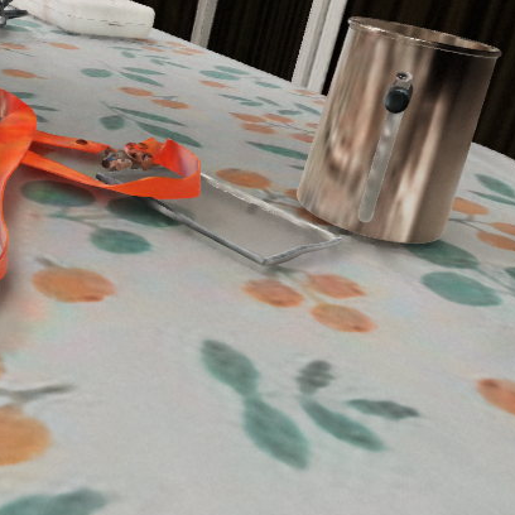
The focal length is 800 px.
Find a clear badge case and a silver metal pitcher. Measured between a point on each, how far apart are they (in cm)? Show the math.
Clear badge case: at (279, 229), depth: about 32.6 cm
Silver metal pitcher: at (396, 189), depth: about 33.7 cm
Difference in the image plane: about 5.4 cm
Depth difference = 33.7 - 32.6 = 1.1 cm
Distance = sqrt(difference in the image plane^2 + depth difference^2) = sqrt(5.4^2 + 1.1^2) = 5.5 cm
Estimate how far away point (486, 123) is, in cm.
82.4
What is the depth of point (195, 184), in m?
0.334
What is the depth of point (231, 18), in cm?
136.9
